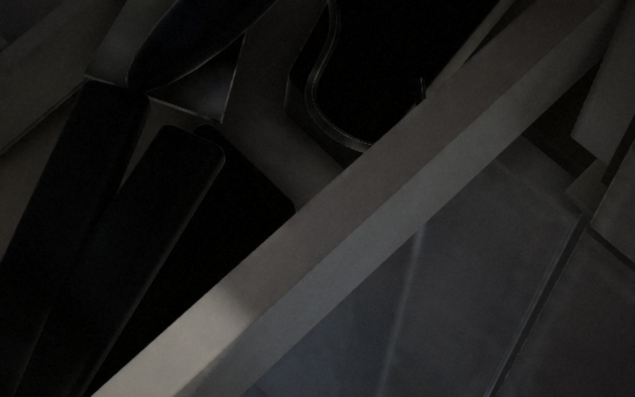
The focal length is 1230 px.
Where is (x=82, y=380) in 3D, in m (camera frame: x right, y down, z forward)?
(-0.062, 0.048, 0.323)

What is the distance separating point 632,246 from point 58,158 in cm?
19.0

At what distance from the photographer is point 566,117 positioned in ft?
1.483

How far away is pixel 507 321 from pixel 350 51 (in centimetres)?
17.8

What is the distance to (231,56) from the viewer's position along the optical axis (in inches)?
15.23

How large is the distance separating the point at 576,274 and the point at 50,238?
0.670 ft

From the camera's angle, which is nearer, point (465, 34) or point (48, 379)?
point (48, 379)

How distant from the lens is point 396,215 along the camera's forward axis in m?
0.351

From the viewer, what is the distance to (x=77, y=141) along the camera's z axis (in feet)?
1.182

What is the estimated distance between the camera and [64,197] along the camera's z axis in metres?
0.350

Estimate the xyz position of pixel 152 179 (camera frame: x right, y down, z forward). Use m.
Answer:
(-0.048, -0.006, 0.356)

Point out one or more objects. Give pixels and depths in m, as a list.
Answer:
- utensil (92, 235): 0.345 m

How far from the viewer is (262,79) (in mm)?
422

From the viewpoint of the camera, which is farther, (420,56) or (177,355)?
(420,56)

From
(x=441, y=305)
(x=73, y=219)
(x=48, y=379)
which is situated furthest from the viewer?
(x=441, y=305)

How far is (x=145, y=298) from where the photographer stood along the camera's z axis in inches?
14.79

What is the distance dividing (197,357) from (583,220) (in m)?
0.193

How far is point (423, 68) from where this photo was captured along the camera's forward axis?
1.306 ft
